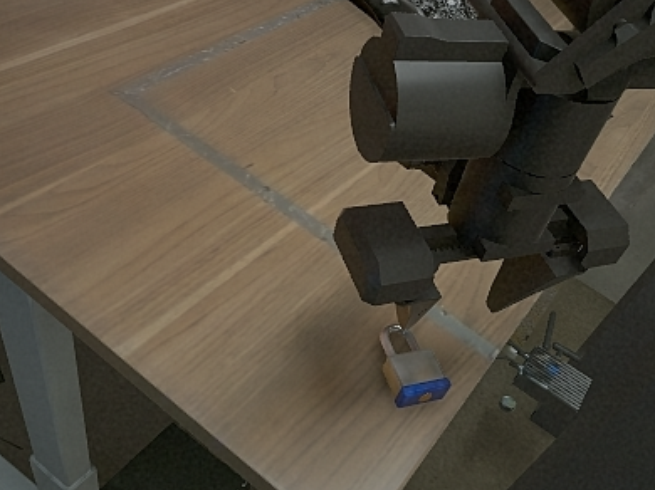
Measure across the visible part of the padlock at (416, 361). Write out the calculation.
Physical span ≈ 4.3 cm
Endpoints: (384, 373), (434, 355)
Apparent span = √((434 − 384)² + (373 − 355)²) = 53 px
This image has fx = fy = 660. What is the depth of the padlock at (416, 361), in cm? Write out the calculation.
Distance = focal length × physical span ÷ apparent span = 660 × 4.3 ÷ 53 = 53.5 cm
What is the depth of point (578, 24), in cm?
28.4
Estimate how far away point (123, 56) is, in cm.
73.0
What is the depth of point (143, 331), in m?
0.505
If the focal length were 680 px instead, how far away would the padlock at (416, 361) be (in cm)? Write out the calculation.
Distance = focal length × physical span ÷ apparent span = 680 × 4.3 ÷ 53 = 55.2 cm
